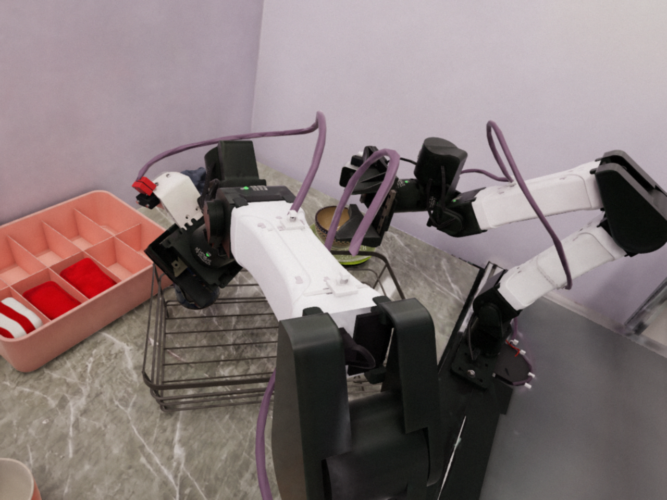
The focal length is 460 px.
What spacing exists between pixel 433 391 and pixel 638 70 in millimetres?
811

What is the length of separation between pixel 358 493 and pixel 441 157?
1.844 feet

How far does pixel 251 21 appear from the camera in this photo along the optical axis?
3.445 ft

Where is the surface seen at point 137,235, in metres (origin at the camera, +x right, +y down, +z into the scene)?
(-0.369, -0.027, 0.859)

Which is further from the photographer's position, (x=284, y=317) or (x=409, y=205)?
(x=409, y=205)

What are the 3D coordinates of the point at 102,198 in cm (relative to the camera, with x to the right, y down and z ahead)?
(-44.5, -9.9, 88.0)

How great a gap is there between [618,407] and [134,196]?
3.410 feet

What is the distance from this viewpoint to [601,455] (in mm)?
745

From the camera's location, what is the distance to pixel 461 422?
0.736 m

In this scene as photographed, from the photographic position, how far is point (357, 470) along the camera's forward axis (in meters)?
0.256

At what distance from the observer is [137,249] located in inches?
34.55

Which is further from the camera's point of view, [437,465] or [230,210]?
[230,210]

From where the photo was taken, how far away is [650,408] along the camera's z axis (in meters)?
0.848

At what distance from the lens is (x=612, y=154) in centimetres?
62.6

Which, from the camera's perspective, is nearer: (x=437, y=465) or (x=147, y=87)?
(x=437, y=465)

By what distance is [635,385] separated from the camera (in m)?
0.884

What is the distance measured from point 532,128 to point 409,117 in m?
0.262

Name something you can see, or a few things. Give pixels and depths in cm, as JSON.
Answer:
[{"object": "black wire dish rack", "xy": [154, 388], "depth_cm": 55.8}]
